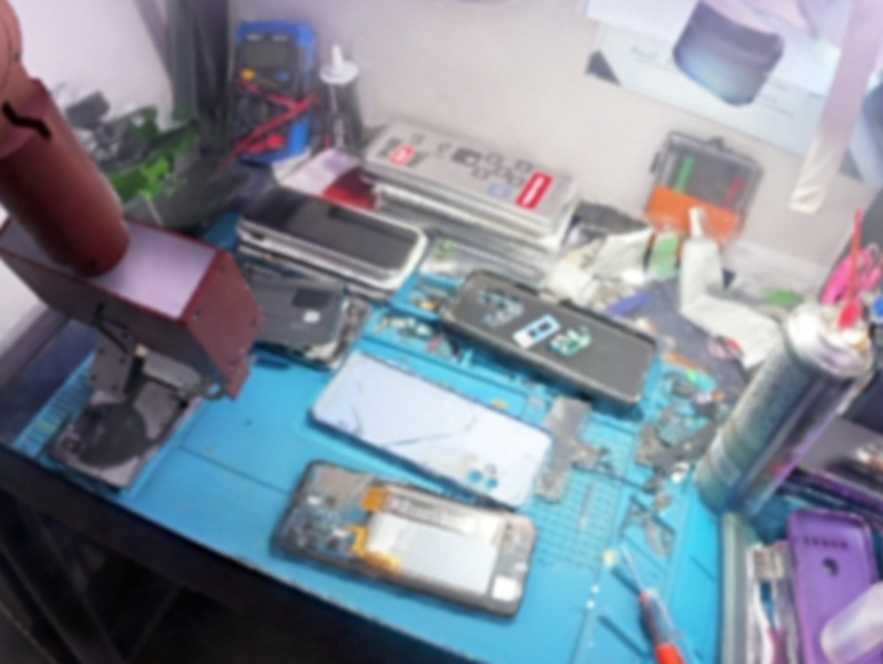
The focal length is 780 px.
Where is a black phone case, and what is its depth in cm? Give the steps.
Position in the image: (602, 374)
Edges: (452, 294), (647, 376)
Apparent size = √((647 - 452)² + (376 - 294)²) = 212 px
Real size ≈ 17.1 cm
Depth = focal length · real size / apparent size = 780 · 17.1 / 212 = 62.9 cm
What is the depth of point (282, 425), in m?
0.551
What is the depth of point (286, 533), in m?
0.482
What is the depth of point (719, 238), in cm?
69.0
